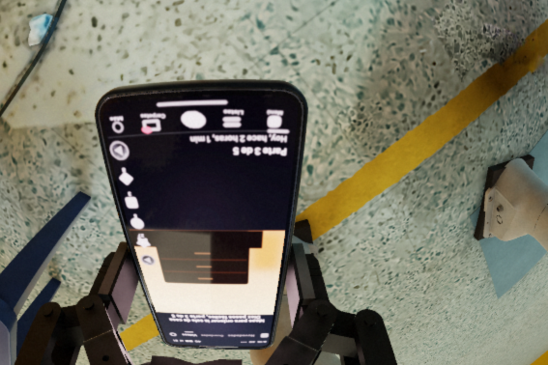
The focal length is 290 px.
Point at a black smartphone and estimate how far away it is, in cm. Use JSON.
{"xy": [214, 290], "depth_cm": 14.8}
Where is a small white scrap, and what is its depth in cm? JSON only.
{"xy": [37, 34], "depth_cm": 30.4}
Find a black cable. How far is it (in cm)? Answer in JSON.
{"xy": [5, 105], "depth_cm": 34.6}
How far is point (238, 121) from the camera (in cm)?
9.6
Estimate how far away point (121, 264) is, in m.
0.126
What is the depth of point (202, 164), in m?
0.106
